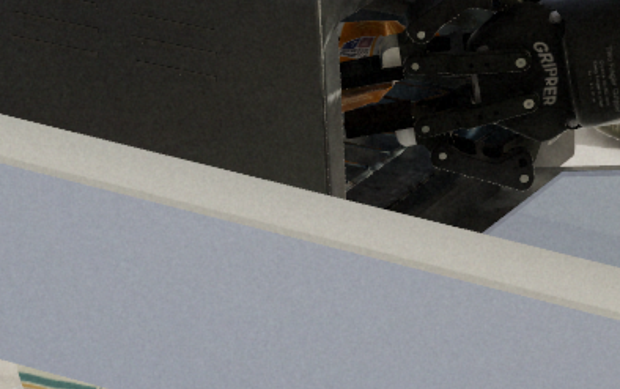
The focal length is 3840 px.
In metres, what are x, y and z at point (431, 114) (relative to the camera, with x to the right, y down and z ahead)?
(0.067, -0.044, 2.102)

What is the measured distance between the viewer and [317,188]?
2016 millimetres

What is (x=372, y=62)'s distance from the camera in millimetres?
2101

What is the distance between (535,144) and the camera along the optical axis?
2.119 meters

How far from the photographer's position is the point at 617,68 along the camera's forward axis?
6.772 ft

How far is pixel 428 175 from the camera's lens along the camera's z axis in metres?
2.227

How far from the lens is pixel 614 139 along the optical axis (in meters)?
2.424

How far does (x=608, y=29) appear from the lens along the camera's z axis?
6.779 feet

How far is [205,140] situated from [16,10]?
4.98 inches

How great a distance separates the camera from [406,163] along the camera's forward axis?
88.40 inches

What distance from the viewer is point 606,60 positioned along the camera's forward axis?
2064mm

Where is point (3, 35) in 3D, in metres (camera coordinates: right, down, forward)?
(-0.165, -0.086, 2.070)

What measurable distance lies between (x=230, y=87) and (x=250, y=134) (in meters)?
0.027

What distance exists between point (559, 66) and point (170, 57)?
0.716 feet

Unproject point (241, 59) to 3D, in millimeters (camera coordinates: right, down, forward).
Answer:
(-36, -71, 2012)
